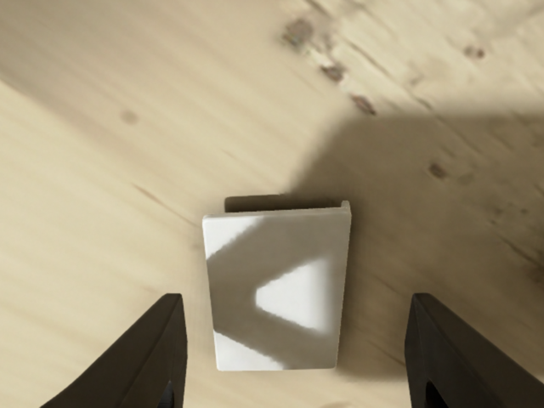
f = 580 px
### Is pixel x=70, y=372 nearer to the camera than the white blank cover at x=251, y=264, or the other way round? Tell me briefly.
The white blank cover at x=251, y=264, it seems.

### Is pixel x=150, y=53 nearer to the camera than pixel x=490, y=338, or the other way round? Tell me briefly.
Pixel x=150, y=53, it seems.

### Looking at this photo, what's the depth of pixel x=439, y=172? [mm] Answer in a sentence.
The depth is 98 mm.

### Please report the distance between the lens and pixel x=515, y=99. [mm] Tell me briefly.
Roughly 89 mm from the viewpoint.

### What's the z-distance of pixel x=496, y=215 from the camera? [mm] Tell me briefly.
Looks like 104 mm.

